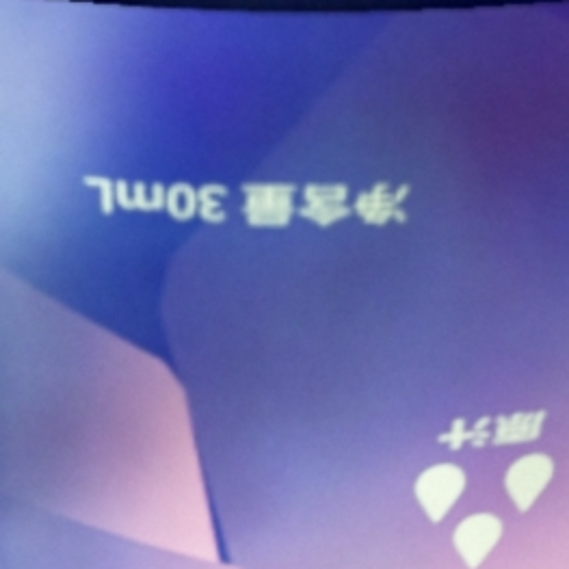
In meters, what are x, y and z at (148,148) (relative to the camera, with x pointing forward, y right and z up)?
(0.101, -0.008, 0.008)

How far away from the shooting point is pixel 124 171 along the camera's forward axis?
10.2 cm

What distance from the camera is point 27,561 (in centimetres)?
12.0

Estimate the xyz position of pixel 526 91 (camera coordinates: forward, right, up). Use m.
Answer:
(0.101, 0.015, 0.012)

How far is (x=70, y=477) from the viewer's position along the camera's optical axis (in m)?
0.115

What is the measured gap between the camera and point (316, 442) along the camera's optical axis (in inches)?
4.41

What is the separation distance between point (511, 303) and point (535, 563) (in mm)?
24

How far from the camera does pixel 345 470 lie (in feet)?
0.373

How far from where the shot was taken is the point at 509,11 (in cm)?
9.8

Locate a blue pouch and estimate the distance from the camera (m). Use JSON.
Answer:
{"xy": [133, 518], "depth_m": 0.116}

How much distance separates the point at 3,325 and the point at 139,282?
11 millimetres

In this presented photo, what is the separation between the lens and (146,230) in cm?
10.3

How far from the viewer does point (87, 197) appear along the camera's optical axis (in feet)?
0.338
